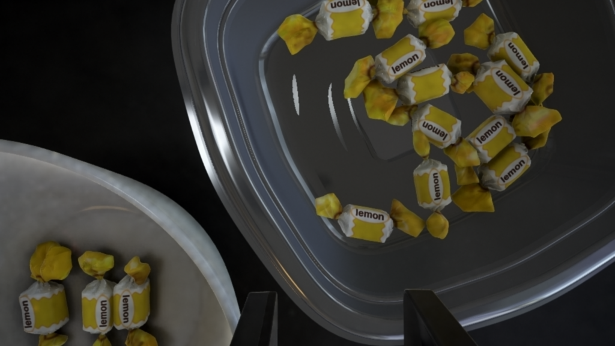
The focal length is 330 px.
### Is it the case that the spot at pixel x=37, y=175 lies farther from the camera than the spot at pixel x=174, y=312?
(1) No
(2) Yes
1

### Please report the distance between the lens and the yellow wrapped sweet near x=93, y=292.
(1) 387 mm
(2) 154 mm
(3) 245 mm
2

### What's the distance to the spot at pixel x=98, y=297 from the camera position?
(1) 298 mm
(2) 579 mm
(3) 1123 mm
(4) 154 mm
4

